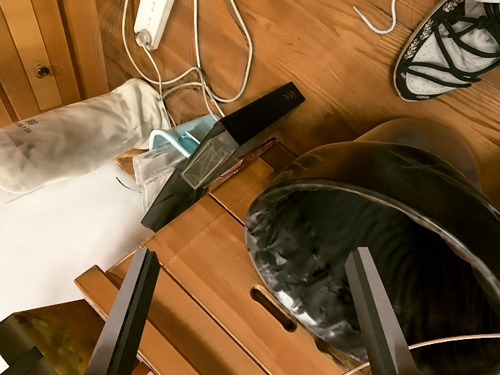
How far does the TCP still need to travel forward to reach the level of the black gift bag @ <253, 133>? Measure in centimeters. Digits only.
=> 30.2
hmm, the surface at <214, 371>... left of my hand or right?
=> left
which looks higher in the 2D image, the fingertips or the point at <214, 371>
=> the fingertips
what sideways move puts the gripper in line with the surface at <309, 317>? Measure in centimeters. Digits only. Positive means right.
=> 8.0
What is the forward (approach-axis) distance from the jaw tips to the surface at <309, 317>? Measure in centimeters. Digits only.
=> 8.7
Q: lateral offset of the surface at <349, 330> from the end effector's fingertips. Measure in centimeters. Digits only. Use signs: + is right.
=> 13.6
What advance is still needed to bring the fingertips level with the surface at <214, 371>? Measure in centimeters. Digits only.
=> 1.6
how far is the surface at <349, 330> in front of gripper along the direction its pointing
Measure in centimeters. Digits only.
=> 6.8
